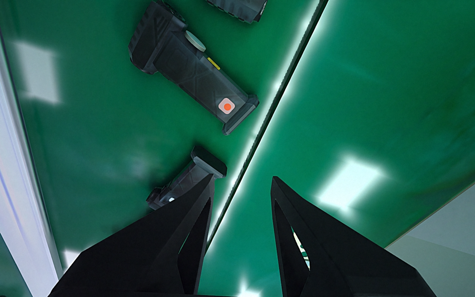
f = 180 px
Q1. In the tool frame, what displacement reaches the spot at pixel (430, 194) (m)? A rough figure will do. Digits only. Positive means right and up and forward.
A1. 0.32, -0.14, 0.15

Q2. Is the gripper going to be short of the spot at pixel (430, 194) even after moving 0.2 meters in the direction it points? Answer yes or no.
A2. no

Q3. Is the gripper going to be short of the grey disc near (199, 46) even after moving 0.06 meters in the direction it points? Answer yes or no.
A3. yes

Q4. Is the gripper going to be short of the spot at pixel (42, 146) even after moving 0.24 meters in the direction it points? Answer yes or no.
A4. no

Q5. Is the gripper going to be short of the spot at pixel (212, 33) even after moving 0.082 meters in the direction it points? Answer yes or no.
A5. yes

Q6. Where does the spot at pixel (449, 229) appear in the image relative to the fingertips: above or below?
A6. below

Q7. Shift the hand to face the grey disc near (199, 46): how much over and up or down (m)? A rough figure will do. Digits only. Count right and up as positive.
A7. -0.05, 0.07

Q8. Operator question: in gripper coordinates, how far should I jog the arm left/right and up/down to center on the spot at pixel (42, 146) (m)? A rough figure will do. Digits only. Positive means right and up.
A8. -0.34, -0.07

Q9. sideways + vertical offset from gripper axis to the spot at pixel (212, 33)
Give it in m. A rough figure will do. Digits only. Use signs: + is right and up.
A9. -0.04, 0.09

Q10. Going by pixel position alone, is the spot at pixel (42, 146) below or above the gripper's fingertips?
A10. above

